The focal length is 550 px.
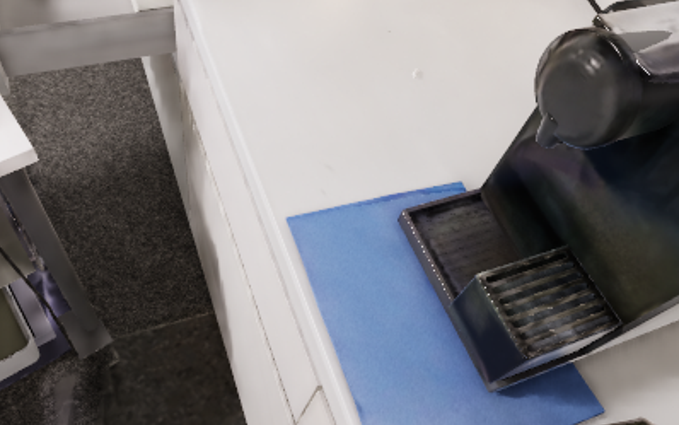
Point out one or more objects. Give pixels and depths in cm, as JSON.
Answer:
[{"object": "blue cloth", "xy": [372, 273], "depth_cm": 50.5}, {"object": "black coffee machine", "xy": [669, 127], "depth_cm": 36.6}]

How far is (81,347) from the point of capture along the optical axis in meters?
1.20

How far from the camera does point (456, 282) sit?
50.7 cm

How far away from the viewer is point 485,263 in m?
0.52

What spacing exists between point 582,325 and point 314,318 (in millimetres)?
209

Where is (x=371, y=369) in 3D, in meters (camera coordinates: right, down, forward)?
(0.025, 0.130, 0.456)

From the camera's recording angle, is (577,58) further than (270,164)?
No

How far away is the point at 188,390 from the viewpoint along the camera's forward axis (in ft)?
4.17

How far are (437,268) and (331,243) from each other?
0.10m

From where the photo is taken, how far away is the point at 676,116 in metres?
0.36

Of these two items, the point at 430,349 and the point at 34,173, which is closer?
the point at 430,349

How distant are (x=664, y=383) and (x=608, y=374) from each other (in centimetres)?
5.0

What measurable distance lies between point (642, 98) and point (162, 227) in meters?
1.34

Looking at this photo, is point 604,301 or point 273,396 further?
point 273,396

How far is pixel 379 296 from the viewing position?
494 mm

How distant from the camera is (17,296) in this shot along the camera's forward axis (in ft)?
3.96

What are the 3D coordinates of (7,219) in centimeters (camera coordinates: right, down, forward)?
(-61.9, 1.3, 95.8)

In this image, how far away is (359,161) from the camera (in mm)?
580
